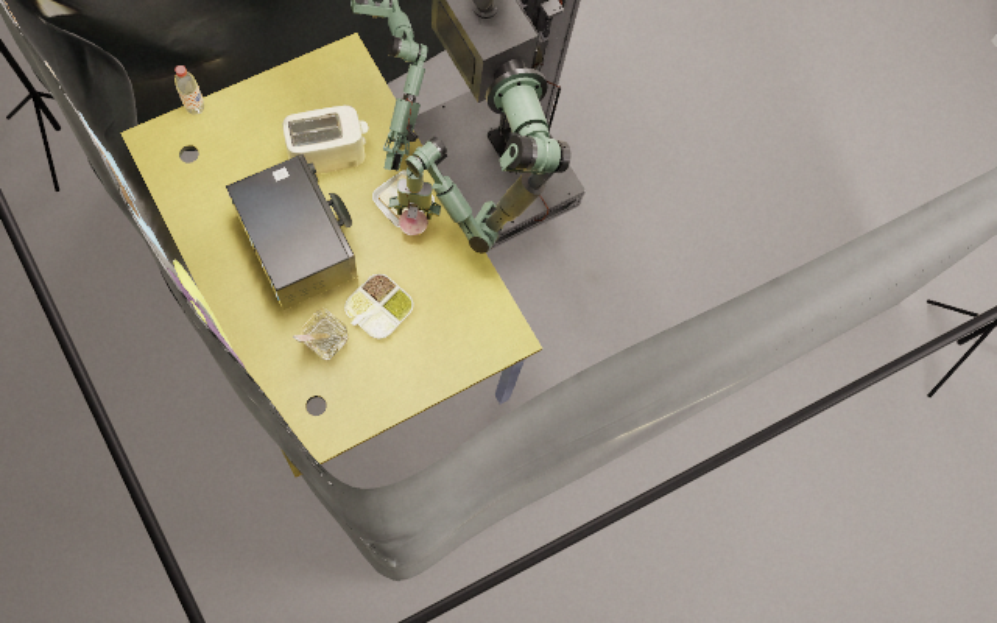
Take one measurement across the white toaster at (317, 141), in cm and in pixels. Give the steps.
Physical size ≈ 24.3 cm
Opposite edges: (286, 148), (367, 132)
Apparent size = √((367 - 286)² + (148 - 132)²) = 83 px
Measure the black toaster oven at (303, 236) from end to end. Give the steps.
Physical size ≈ 38.5 cm
Opposite edges: (271, 166), (328, 289)
Apparent size = √((328 - 271)² + (289 - 166)²) = 136 px
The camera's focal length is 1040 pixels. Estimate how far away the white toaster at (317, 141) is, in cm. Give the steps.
Depth = focal length × physical size / apparent size = 1040 × 24.3 / 83 = 304.5 cm
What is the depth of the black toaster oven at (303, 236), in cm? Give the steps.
Depth = focal length × physical size / apparent size = 1040 × 38.5 / 136 = 294.4 cm
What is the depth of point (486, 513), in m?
3.14
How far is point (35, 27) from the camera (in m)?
2.98
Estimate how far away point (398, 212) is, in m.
3.08
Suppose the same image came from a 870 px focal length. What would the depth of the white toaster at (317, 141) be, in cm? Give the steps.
Depth = focal length × physical size / apparent size = 870 × 24.3 / 83 = 254.7 cm
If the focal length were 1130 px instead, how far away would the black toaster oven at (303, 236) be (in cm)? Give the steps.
Depth = focal length × physical size / apparent size = 1130 × 38.5 / 136 = 319.9 cm
